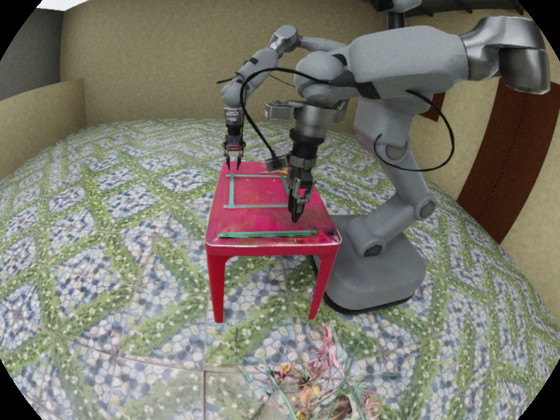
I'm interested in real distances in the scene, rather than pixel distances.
measured distance the spot at pixel [370, 136] to the spot at pixel [365, 90]	43.7 cm
closer to viewer the spot at pixel [409, 254] vs the spot at pixel [324, 69]	the spot at pixel [324, 69]
measured depth of the spot at pixel [365, 90]	27.7 cm
the spot at pixel [370, 136] camera range	67.1 cm
3D dist the spot at pixel [349, 64] to the spot at pixel [392, 376]	115.0 cm
the spot at pixel [349, 64] distance from viewpoint	27.9 cm
